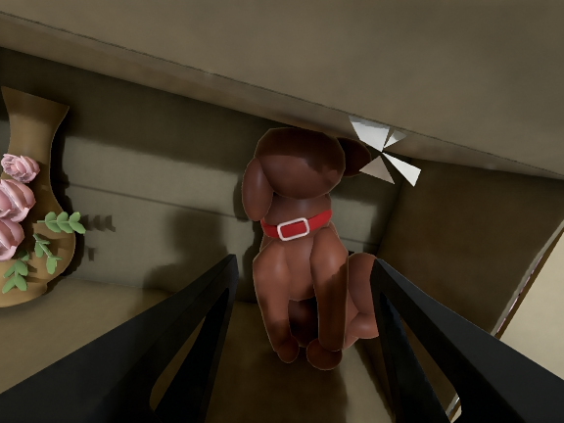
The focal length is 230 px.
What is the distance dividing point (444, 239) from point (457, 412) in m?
0.075

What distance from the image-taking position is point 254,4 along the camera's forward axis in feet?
0.118

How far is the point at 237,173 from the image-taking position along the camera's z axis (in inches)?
6.43

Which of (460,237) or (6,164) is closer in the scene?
(460,237)

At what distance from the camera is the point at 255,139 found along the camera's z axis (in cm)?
15.7

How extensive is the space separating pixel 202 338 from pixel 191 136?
4.68 inches

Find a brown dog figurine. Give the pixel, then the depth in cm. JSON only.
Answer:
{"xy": [337, 302], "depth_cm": 11.9}

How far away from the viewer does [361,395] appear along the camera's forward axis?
0.136 meters

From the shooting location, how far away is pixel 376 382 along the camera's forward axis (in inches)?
5.72

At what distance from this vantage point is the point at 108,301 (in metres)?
0.171

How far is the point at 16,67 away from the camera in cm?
14.6

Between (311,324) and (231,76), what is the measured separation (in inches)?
5.19

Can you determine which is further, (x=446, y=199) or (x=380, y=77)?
(x=446, y=199)

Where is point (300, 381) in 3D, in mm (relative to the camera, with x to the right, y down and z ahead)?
(12, 100, 138)

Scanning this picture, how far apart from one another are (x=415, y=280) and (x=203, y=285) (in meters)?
0.118

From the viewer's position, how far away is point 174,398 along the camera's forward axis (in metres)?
0.082

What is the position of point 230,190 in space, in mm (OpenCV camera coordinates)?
(-34, -15, 167)

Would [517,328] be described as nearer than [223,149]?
Yes
